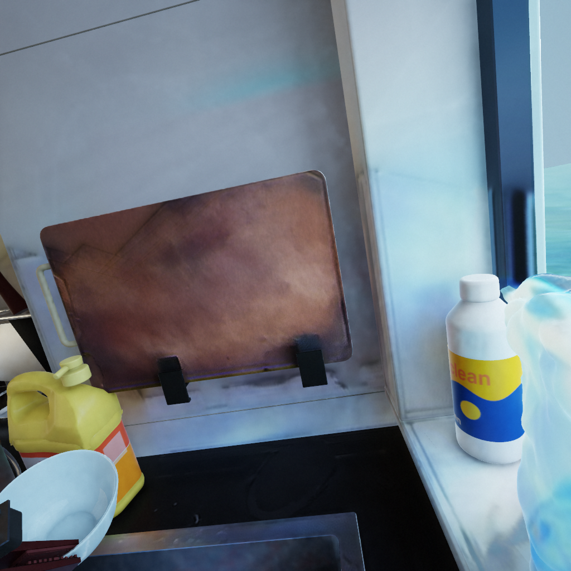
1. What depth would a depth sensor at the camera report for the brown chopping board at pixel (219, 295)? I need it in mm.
425
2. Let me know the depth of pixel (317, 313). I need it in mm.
419
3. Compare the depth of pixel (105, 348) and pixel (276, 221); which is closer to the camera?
pixel (276, 221)
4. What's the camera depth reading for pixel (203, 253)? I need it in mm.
415
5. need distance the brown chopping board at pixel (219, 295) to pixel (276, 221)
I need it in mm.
122
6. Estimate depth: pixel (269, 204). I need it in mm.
394
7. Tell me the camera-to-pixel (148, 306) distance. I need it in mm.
438
